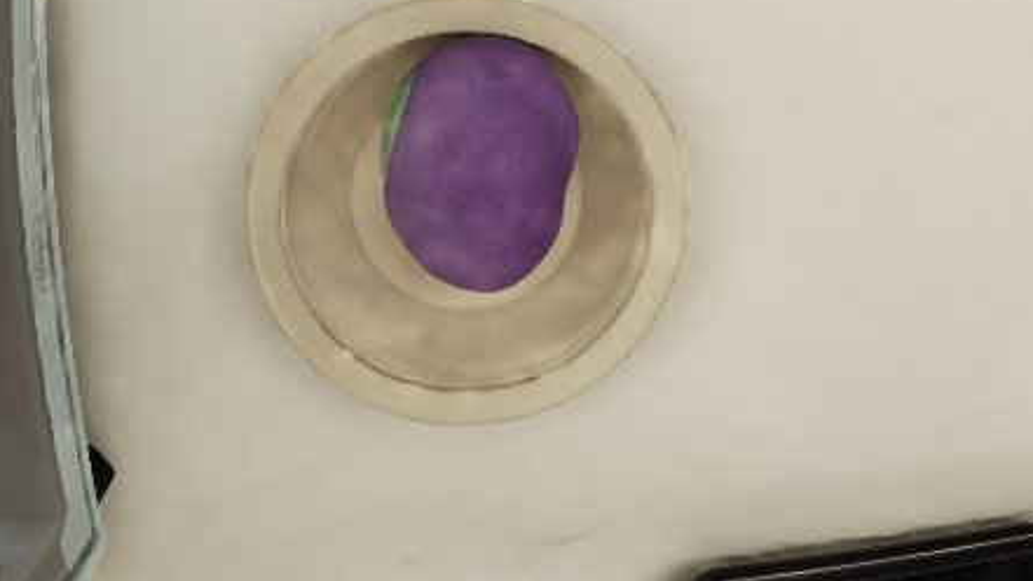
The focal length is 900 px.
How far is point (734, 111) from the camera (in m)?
0.341
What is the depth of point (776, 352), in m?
0.379
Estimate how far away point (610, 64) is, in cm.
29.3
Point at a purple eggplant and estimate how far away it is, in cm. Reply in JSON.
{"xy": [493, 106], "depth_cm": 26.8}
